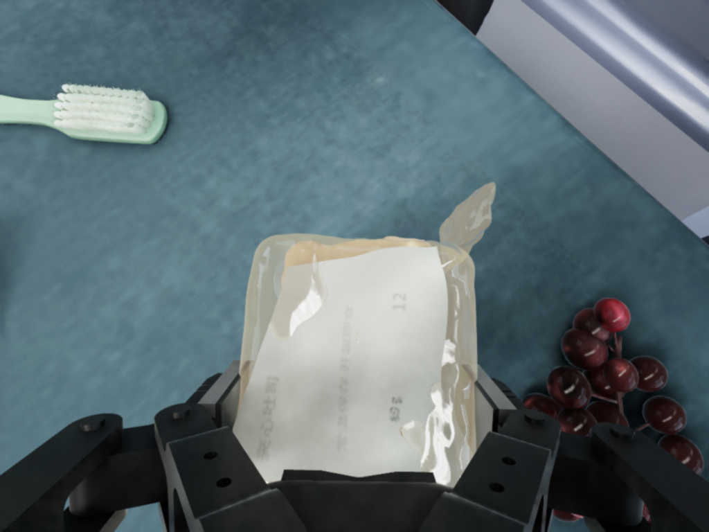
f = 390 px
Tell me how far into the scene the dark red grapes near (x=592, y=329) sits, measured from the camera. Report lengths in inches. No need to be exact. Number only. 9
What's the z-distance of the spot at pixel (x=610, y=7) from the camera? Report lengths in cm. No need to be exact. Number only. 33
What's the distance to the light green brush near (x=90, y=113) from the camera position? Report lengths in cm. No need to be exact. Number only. 27
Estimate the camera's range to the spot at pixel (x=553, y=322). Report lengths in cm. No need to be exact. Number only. 24
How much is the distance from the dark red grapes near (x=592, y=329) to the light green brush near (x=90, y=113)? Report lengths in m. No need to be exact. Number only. 0.34
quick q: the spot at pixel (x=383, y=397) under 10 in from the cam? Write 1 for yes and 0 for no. 1
